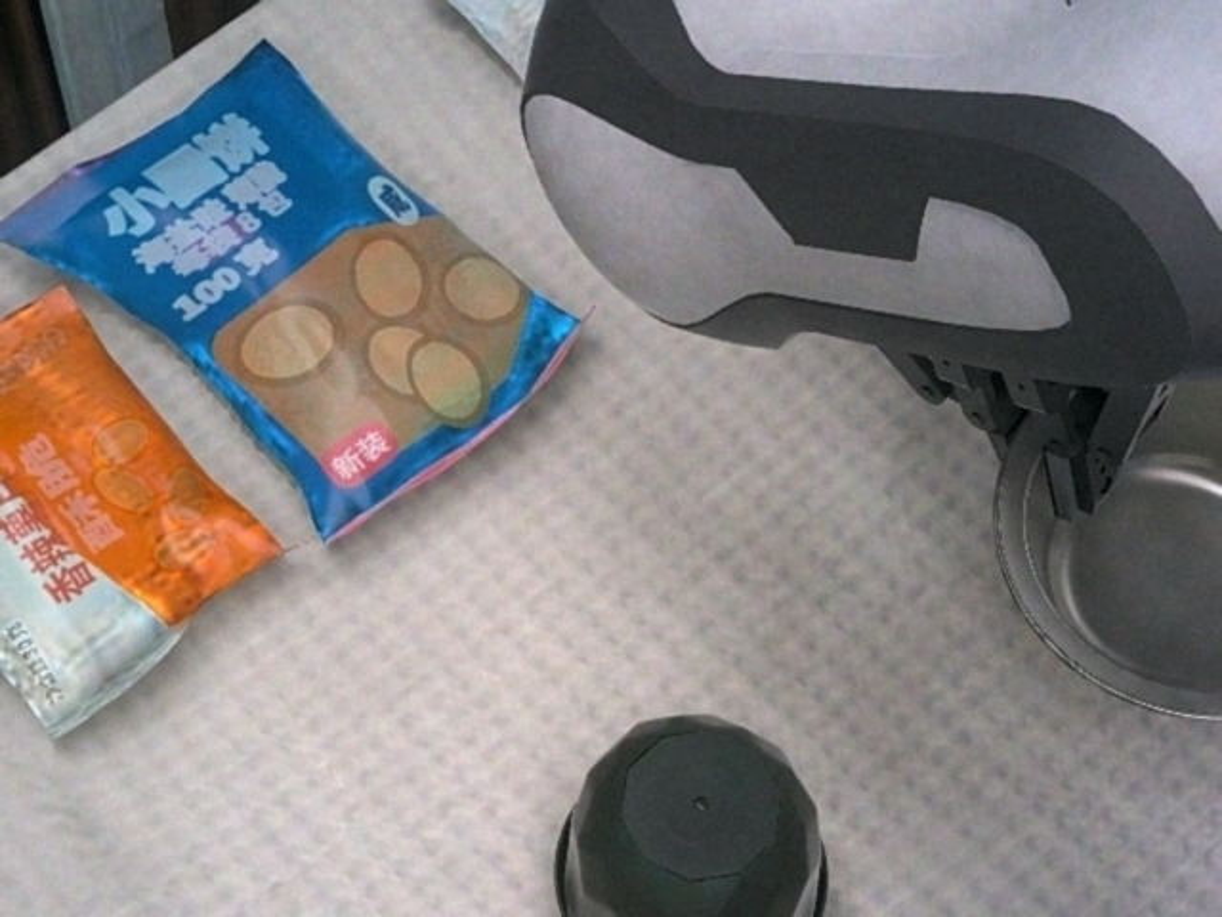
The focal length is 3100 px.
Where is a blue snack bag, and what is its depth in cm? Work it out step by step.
Position in the image: (317, 360)
Edges: (147, 133), (479, 441)
Apparent size = sqrt((479 - 147)^2 + (441 - 133)^2) = 453 px
Real size: about 15.4 cm
Distance = focal length * real size / apparent size = 3100 * 15.4 / 453 = 105.4 cm
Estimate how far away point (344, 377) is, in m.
0.996
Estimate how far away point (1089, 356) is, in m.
0.574
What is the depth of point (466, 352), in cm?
101.1
